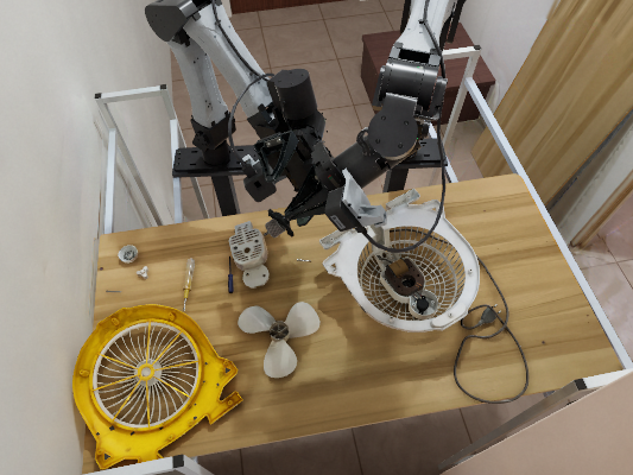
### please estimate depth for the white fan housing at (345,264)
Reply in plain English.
The distance between the camera and the white fan housing at (345,264) comes out to 90.1 cm.

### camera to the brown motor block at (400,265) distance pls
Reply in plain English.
Seen from the camera, the brown motor block at (400,265) lies at a depth of 93.8 cm.

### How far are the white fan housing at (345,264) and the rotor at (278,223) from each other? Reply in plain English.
As the crow flies, the white fan housing at (345,264) to the rotor at (278,223) is 26.7 cm.

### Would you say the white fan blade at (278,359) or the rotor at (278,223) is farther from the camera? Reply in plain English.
Measured from the camera, the farther of the white fan blade at (278,359) and the rotor at (278,223) is the white fan blade.

